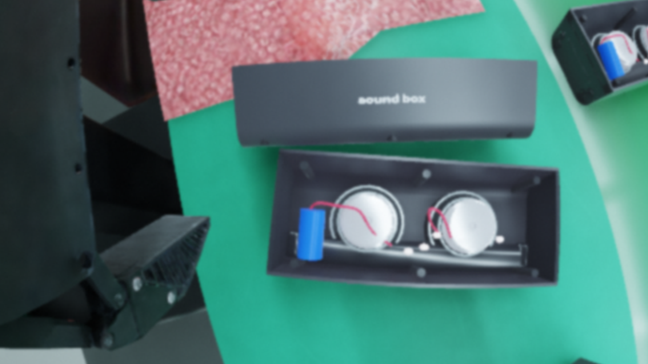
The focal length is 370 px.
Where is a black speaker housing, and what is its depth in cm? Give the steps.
Position in the image: (506, 103)
Opposite edges: (384, 58), (386, 142)
Apparent size = √((386 - 384)² + (142 - 58)²) = 84 px
Actual size ≈ 5.9 cm
Distance from the camera = focal length · actual size / apparent size = 370 · 5.9 / 84 = 26.0 cm
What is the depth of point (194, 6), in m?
0.353
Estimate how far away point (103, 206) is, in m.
0.505
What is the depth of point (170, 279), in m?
0.132
